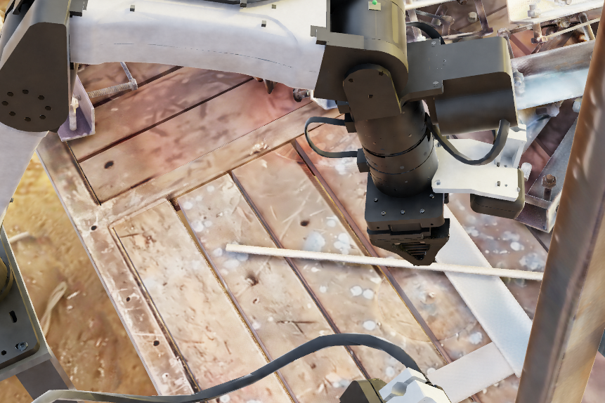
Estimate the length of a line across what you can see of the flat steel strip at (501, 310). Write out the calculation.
Real size ≈ 4.2 cm
Edge pixels: (481, 325), (516, 300)
Size in pixels = sqrt((516 - 481)^2 + (325 - 300)^2) = 43 px
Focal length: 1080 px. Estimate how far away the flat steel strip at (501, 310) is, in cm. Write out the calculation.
Depth = focal length * real size / size in pixels = 1080 * 4.2 / 43 = 105.5 cm
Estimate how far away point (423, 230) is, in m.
0.893
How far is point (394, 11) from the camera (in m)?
0.781
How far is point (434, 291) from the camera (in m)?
1.049
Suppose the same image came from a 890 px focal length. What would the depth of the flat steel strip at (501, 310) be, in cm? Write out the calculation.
Depth = focal length * real size / size in pixels = 890 * 4.2 / 43 = 86.9 cm
